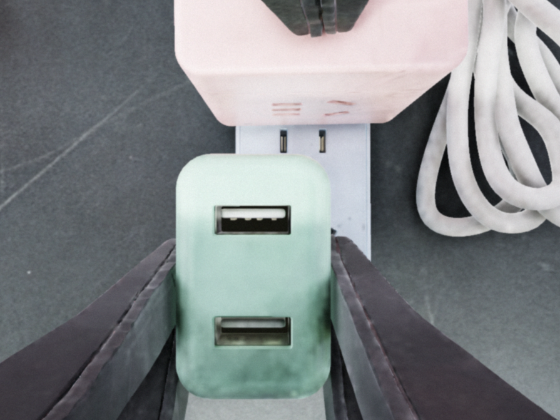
Estimate the green plug at (247, 332)'s real width, not how big it looks in the image. (in inches) No need to be exact. Number only.
1

How far away does the green plug at (247, 332) sit from the point where this was shot? (in inches) No need to be exact. Number only.
3

